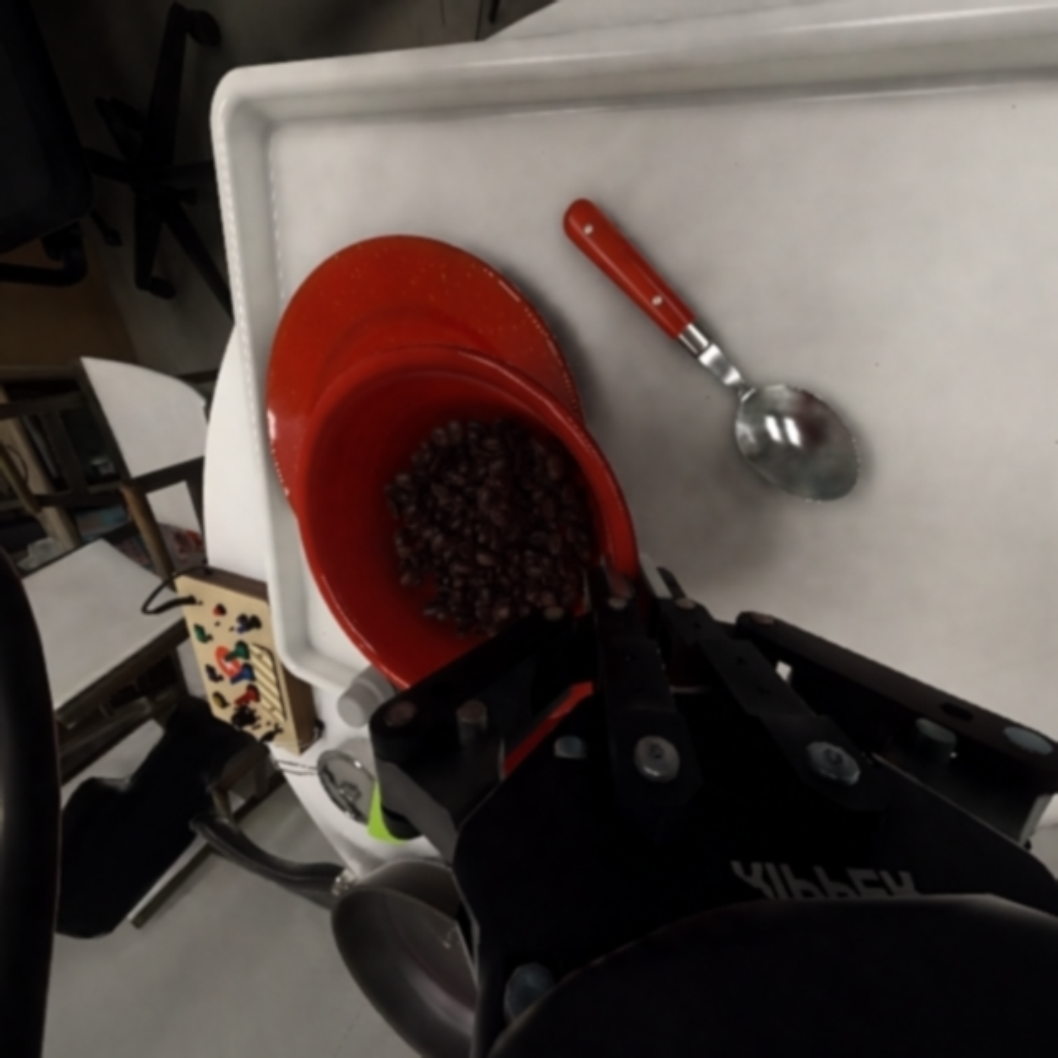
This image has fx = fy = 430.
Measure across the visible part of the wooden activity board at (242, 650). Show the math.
Physical span ≈ 23.6 cm
Endpoints: (184, 568), (310, 747)
Span in the image = √((310 - 184)² + (747 - 568)²) = 219 px
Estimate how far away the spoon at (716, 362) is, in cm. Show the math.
Physical span ≈ 19.3 cm
Endpoints: (565, 210), (847, 493)
Span in the image = √((847 - 565)² + (493 - 210)²) = 400 px
Depth = focal length × physical span / span in the image = 430 × 19.3 / 400 = 20.7 cm
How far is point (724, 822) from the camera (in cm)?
6.4
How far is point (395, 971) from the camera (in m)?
0.556
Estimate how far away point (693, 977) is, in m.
0.031
